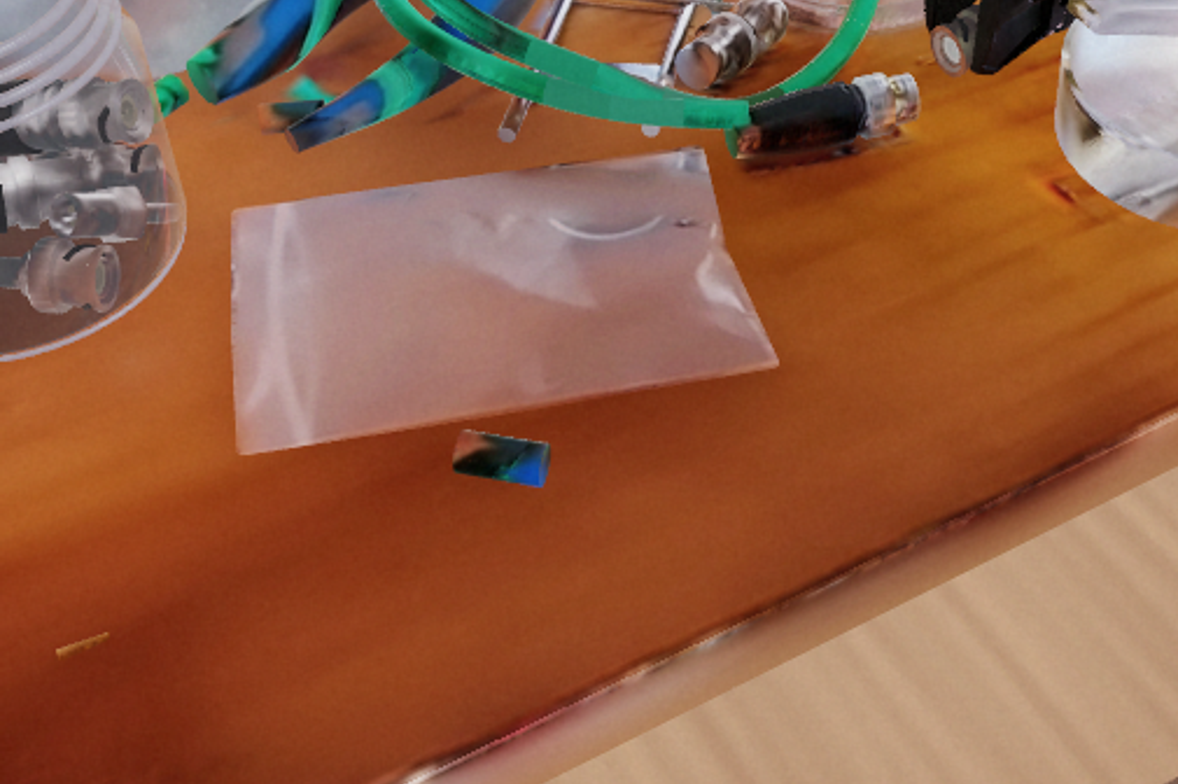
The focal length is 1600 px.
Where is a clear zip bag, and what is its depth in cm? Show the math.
Pixel: (563, 246)
Edges: (231, 333), (730, 255)
Span in the image = √((730 - 231)² + (333 - 255)²) = 505 px
Actual span ≈ 10.0 cm
Depth = focal length × actual span / span in the image = 1600 × 10.0 / 505 = 31.7 cm
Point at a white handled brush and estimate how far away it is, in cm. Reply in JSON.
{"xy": [1174, 5], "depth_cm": 34.5}
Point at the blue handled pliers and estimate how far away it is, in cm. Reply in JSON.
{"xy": [269, 40], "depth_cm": 36.3}
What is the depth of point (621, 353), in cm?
31.0
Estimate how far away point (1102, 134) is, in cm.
34.0
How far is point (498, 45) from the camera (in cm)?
34.4
